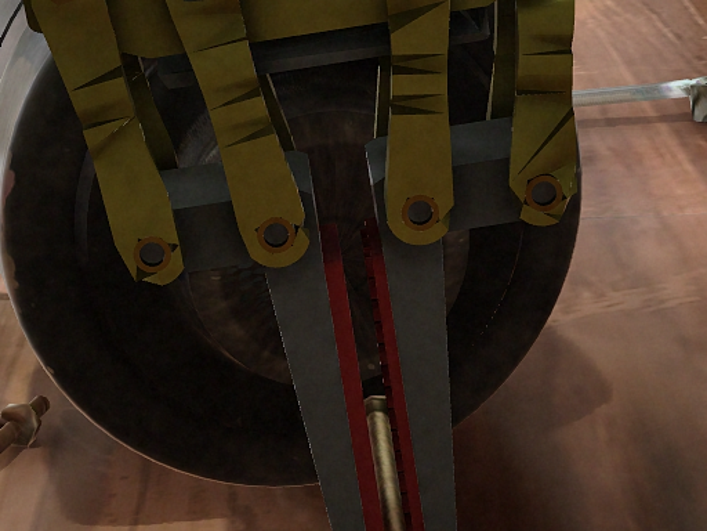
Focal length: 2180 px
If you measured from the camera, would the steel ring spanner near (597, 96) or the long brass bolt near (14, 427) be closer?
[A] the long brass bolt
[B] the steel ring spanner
[A]
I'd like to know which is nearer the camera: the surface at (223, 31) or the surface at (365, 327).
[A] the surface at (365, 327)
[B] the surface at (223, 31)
[B]
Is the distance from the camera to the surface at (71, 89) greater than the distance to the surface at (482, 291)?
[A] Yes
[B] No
[B]
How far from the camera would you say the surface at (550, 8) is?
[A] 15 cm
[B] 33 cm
[B]
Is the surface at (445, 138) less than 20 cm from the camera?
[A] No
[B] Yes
[A]
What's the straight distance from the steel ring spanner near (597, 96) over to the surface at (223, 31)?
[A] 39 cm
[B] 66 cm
[A]
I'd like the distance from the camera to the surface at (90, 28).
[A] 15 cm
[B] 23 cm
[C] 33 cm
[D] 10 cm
[C]
